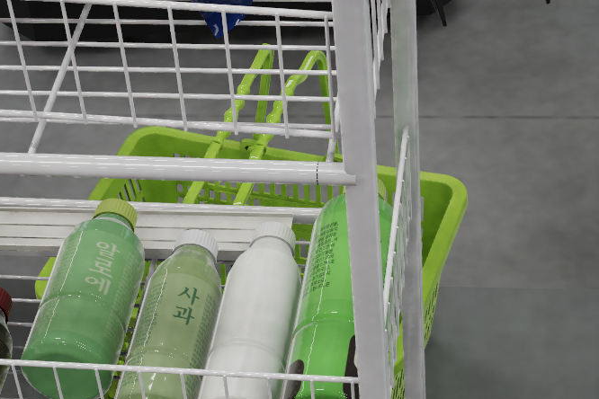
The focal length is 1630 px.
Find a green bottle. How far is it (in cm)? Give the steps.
Location: (85, 294)
Edge pixels: (47, 280), (133, 308)
Size in the image = sqrt((133 - 47)^2 + (308 - 280)^2) = 90 px
Actual size: about 6.2 cm
Depth = focal length * actual size / size in the image = 1630 * 6.2 / 90 = 112.3 cm
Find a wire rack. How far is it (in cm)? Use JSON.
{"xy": [361, 92], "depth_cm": 80.7}
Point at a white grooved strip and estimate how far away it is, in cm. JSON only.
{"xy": [8, 252], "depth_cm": 121.2}
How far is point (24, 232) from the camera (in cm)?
122.1
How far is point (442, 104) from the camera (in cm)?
190.0
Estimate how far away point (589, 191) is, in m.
1.768
